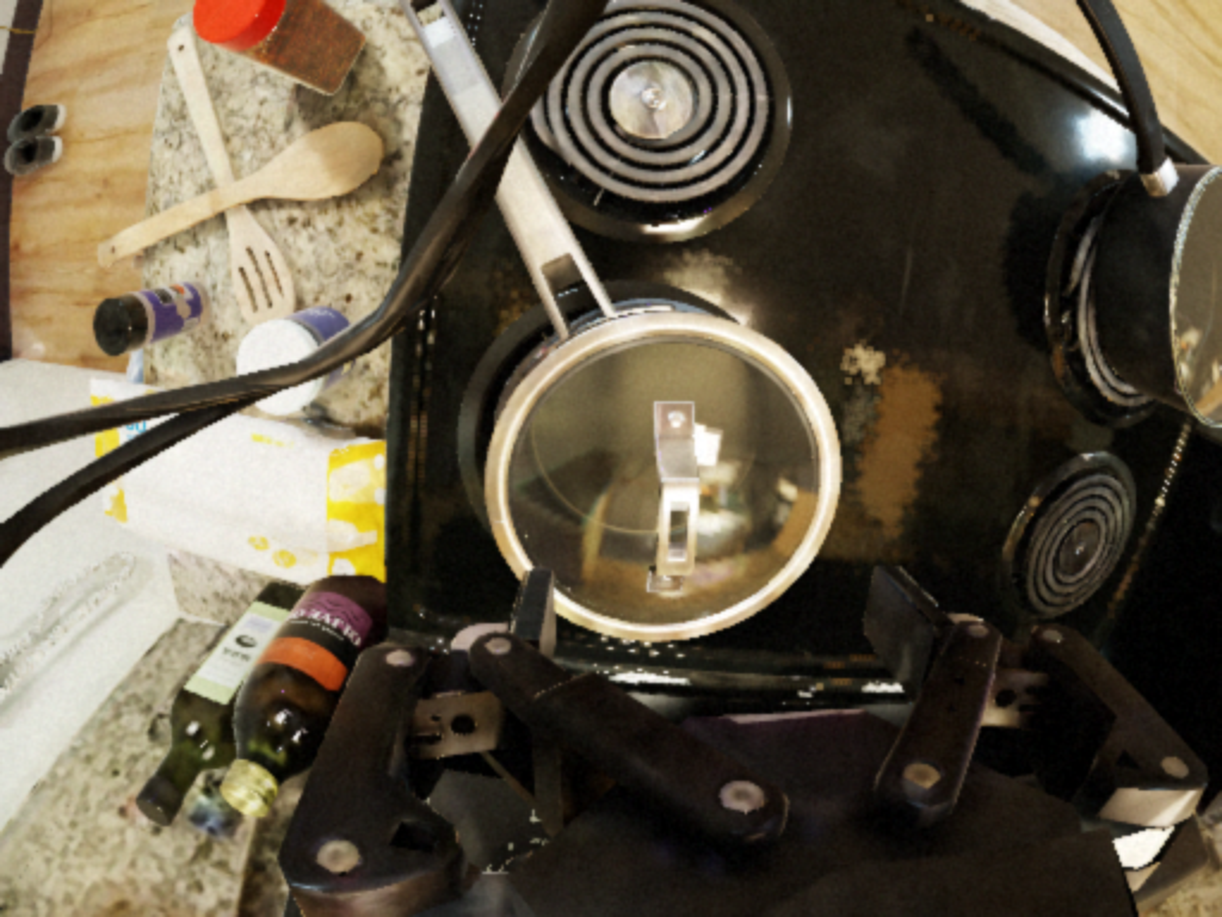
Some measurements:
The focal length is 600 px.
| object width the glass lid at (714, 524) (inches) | 6.9 |
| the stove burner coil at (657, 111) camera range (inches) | 12.9 |
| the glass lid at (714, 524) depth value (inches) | 11.2 |
